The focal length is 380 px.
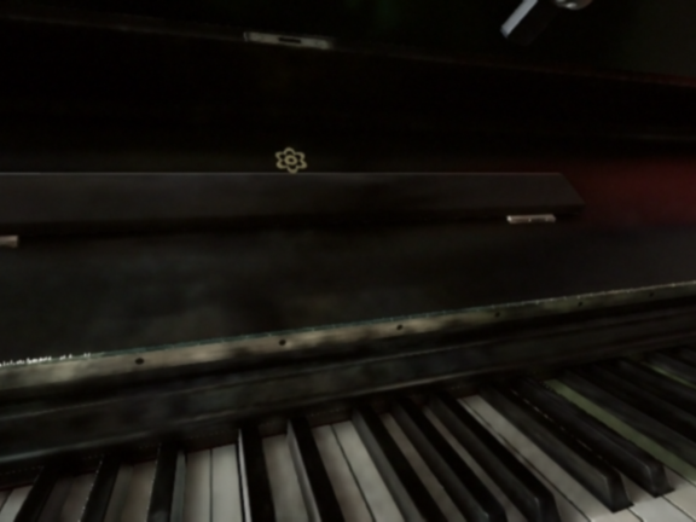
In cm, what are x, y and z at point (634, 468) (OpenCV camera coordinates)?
(14.9, 10.8, 20.5)

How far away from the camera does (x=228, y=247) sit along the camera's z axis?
8.70 inches

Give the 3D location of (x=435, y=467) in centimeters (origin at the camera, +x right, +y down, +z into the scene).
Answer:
(4.6, 10.9, 20.4)

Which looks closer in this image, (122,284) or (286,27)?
(122,284)

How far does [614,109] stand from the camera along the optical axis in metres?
0.369

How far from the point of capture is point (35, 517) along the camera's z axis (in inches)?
6.16

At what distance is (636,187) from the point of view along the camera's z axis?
35.8 cm

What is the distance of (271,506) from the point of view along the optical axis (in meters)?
0.166

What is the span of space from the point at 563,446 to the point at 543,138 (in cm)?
26.6

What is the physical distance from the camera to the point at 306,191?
9.61 inches

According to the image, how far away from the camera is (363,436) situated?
0.226 metres

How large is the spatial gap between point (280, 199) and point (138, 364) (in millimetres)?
122

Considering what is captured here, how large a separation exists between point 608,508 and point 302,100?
298 millimetres

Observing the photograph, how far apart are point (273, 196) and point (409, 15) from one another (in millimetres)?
233

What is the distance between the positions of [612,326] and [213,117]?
0.339 meters

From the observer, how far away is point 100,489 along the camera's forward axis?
0.563 feet

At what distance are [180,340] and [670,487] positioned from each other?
26.1cm

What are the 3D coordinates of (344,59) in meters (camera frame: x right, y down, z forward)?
(-0.003, -0.136, 0.258)

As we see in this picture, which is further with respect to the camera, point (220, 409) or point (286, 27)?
point (286, 27)

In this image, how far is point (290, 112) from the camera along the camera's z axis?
0.936ft

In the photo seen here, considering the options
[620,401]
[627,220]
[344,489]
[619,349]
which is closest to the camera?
[344,489]

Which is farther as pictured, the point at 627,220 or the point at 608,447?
the point at 627,220

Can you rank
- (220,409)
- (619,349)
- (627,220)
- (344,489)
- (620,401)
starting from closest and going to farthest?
(344,489) → (220,409) → (620,401) → (619,349) → (627,220)
